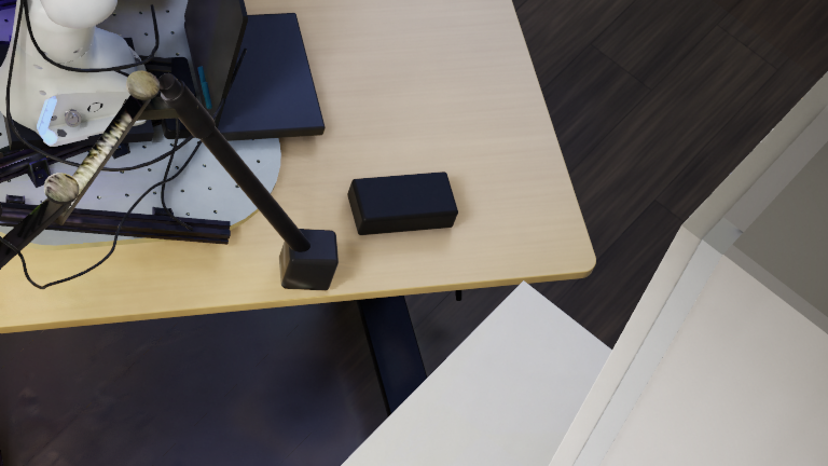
Q1. 0.05 metres wide hole, the black rectangular block near 388,206 pass or not
Answer yes or no.
A1. no

Q2. If I'm looking through this camera, how far away is the black rectangular block near 388,206 (meters)? Digits only.
A2. 3.73

Q3. Can you estimate how long the black rectangular block near 388,206 is (meters)? Digits only.
A3. 0.15

